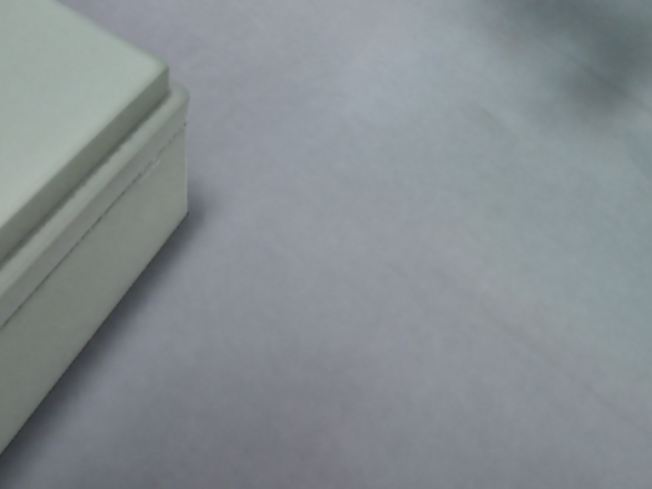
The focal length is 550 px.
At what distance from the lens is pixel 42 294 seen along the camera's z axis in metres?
0.164

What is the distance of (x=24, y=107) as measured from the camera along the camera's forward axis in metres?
0.162

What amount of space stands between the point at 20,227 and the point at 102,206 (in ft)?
0.093

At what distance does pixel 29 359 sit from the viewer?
0.570 ft

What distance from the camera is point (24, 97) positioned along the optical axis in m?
0.164

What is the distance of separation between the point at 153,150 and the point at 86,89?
2.9cm

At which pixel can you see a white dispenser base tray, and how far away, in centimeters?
(114, 255), 20.0 centimeters

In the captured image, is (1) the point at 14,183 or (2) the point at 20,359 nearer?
(1) the point at 14,183

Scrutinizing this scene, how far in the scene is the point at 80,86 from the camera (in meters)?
0.172

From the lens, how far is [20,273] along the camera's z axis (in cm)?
14.8

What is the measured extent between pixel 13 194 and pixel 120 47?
6.7 cm

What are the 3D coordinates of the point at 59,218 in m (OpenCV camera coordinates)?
(-0.079, -0.007, 0.159)

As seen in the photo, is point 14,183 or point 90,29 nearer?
point 14,183

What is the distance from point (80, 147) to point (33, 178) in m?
0.017

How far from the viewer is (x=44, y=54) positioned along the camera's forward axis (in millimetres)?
174

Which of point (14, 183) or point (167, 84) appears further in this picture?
point (167, 84)

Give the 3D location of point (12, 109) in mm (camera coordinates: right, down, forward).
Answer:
(-93, -40, 160)

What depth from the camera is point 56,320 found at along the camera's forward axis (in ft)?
0.588
